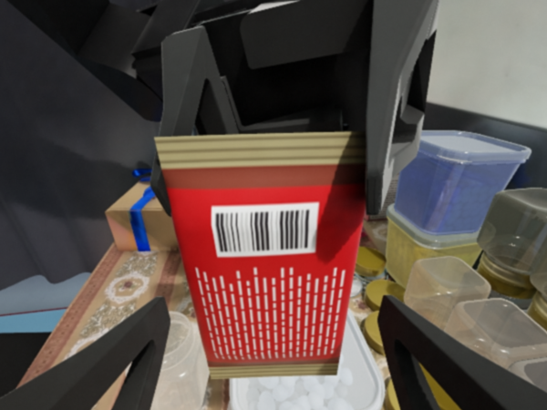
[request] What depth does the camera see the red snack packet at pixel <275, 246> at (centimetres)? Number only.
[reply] 9.2
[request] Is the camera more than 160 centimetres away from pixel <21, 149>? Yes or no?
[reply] no
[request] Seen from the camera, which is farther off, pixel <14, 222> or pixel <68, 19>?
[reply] pixel <14, 222>
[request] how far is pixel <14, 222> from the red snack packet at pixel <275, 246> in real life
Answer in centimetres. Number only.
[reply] 116.6
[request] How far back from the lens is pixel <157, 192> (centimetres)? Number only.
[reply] 8.7
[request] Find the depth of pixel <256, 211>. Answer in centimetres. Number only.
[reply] 8.7
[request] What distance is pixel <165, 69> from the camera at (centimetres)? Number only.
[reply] 11.2
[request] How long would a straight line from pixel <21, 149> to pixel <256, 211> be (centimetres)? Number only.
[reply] 104.9
